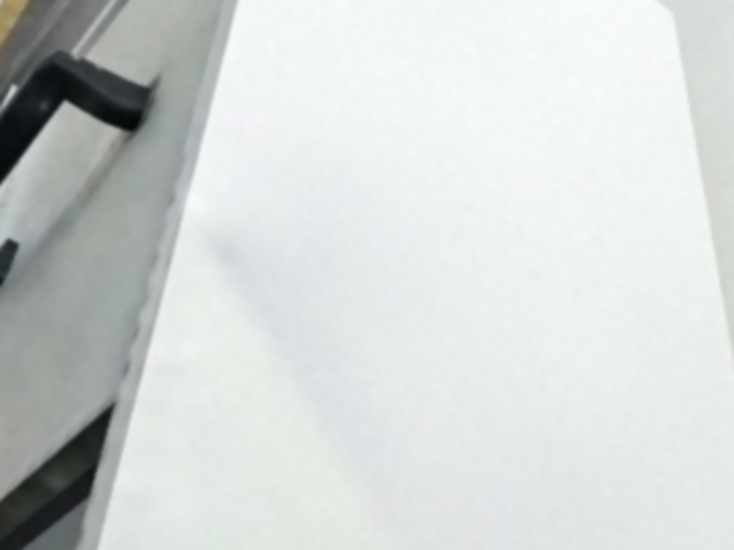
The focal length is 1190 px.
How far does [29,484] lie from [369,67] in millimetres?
261

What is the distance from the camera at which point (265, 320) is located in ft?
1.488

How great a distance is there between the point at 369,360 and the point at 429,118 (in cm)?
17.1

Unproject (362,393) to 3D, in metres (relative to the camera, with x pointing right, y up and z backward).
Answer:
(-0.002, -0.046, -0.468)

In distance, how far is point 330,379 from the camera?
46.0cm

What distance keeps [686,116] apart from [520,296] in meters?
0.298

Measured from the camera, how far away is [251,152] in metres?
0.499

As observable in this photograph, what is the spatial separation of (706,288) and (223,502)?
1.284 ft

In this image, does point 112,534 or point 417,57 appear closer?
point 112,534

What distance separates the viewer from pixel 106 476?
38.2 cm

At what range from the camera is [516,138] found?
650 millimetres

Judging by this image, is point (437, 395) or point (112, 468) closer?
point (112, 468)

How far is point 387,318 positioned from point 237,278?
0.076 m

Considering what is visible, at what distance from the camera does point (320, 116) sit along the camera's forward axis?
1.787 ft

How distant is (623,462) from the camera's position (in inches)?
21.94

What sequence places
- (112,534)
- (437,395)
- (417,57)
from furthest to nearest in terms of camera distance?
(417,57) > (437,395) > (112,534)

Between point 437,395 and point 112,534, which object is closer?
point 112,534

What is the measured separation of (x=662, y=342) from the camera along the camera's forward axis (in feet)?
2.083

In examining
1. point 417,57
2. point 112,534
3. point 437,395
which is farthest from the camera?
point 417,57

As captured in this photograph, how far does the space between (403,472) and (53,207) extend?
343 mm

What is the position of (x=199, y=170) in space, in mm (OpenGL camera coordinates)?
(-67, 42, -472)

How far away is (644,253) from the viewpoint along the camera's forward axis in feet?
2.207

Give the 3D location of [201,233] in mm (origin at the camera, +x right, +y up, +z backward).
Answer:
(-64, 16, -455)
